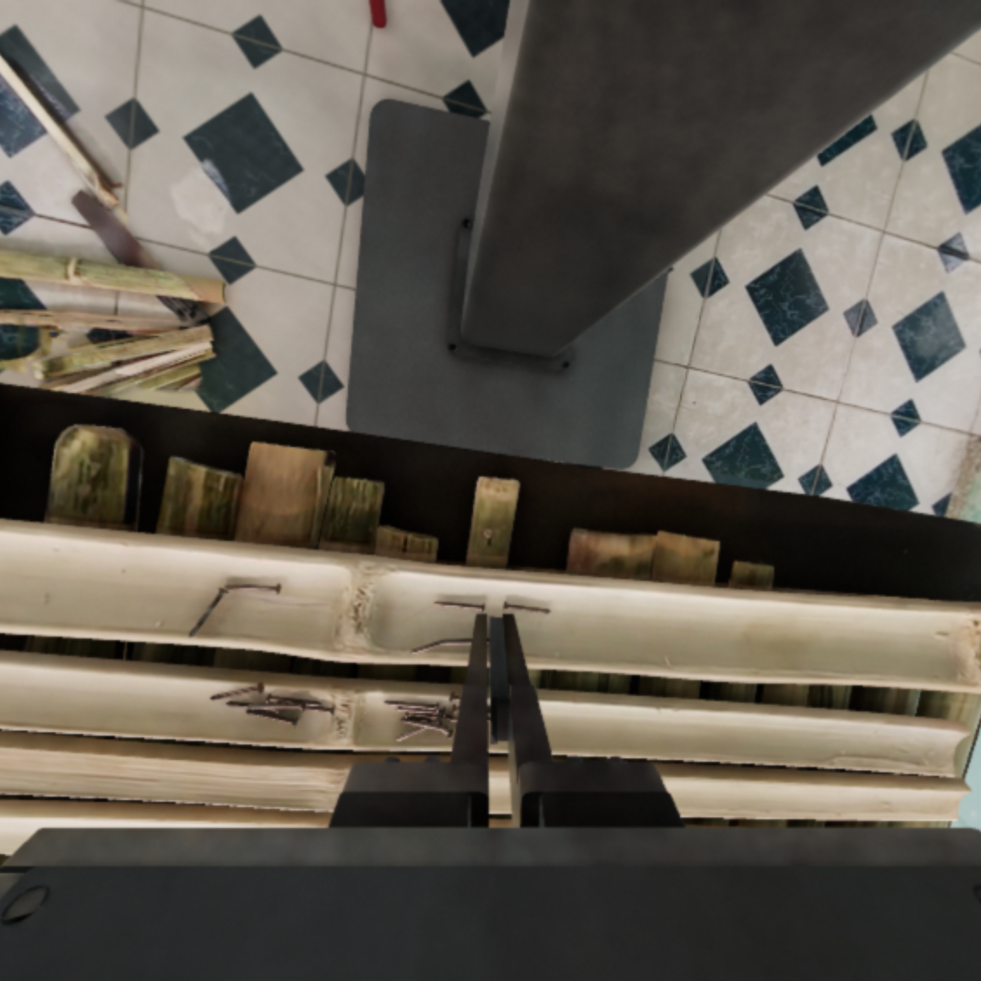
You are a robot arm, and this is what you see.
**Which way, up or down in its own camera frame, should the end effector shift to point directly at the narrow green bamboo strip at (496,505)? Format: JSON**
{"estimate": "up"}

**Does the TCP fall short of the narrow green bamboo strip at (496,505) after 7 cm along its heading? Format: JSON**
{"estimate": false}

